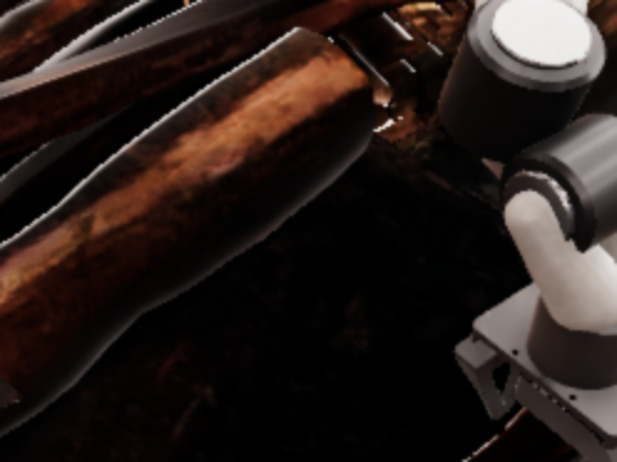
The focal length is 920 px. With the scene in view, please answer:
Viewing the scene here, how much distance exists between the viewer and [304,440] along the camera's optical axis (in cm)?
64.7

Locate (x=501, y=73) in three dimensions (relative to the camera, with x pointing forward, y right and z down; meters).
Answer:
(0.446, 0.084, -0.070)

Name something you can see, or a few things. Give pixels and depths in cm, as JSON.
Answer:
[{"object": "wooden slab", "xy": [90, 83], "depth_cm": 82.8}]

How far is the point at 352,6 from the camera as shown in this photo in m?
0.85

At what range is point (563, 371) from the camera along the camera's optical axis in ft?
1.66

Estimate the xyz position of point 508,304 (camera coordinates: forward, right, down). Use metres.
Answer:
(0.556, 0.114, 0.044)

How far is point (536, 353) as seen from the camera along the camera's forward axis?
0.52m

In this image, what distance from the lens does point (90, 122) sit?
0.84m

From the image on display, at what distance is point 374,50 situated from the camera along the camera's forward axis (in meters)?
1.56

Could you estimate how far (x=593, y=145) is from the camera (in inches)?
18.08

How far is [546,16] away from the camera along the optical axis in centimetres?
46.3
